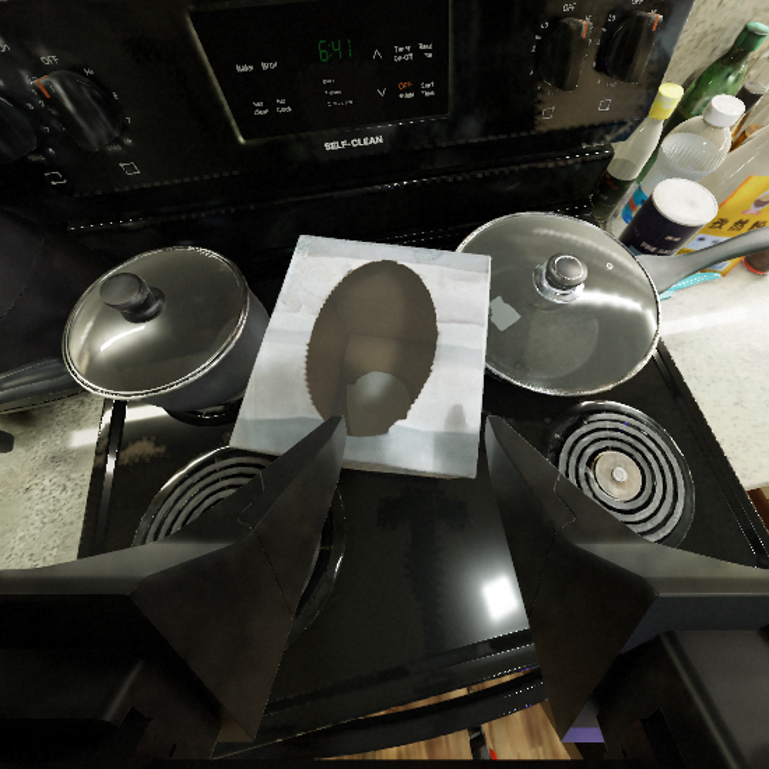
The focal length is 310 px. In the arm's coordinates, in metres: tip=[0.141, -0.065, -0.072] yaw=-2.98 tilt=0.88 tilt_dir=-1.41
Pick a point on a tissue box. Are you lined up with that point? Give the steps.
Tissue box: pixel (326, 348)
Going straight down, the gripper lands at: (417, 439)
Offset right in the picture ≈ -0.046 m
Offset up in the picture ≈ 0.043 m
Picture right, in the arm's axes = (cos(yaw), sin(yaw)) = (cos(-2.98), sin(-2.98)) = (-0.987, -0.161)
Picture up, in the arm's axes = (-sin(yaw), cos(yaw)) = (0.161, -0.987)
Move = offset right × picture right + offset up × picture up = -0.046 × (-0.987, -0.161) + 0.043 × (0.161, -0.987) = (0.052, -0.035) m
New position = tip + move = (0.141, -0.065) + (0.052, -0.035) = (0.193, -0.100) m
Length of the move = √(0.052² + (-0.035)²) = 0.063 m
Lined up (within 0.02 m)? 0.063 ≥ 0.02, so no
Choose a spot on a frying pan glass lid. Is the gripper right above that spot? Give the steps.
Frying pan glass lid: pixel (564, 336)
Going straight down, the gripper lands at: (417, 439)
Offset right in the picture ≈ 0.157 m
Offset up in the picture ≈ 0.140 m
Picture right, in the arm's axes = (cos(yaw), sin(yaw)) = (cos(-2.98), sin(-2.98)) = (-0.987, -0.161)
Picture up, in the arm's axes = (-sin(yaw), cos(yaw)) = (0.161, -0.987)
Move = offset right × picture right + offset up × picture up = 0.157 × (-0.987, -0.161) + 0.140 × (0.161, -0.987) = (-0.132, -0.163) m
New position = tip + move = (0.141, -0.065) + (-0.132, -0.163) = (0.009, -0.228) m
Length of the move = √((-0.132)² + (-0.163)²) = 0.210 m
Lined up (within 0.02 m)? 0.210 ≥ 0.02, so no
